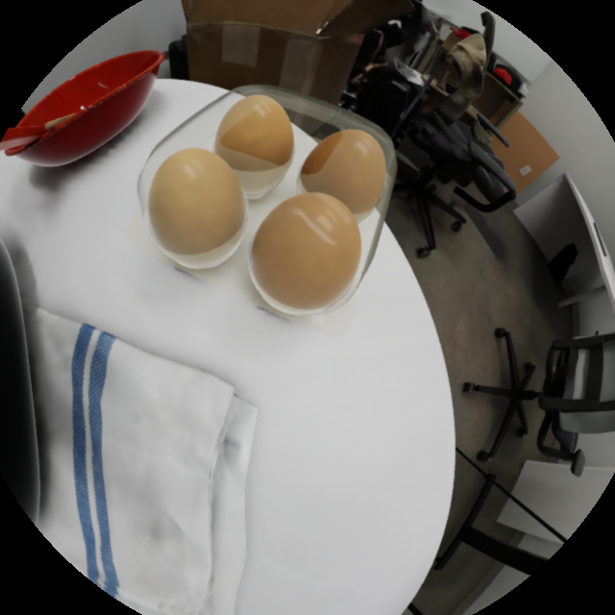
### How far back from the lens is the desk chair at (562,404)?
475 millimetres.

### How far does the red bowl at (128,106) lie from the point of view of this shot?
96 millimetres.

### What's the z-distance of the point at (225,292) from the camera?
113 millimetres.

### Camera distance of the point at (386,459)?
108 millimetres.

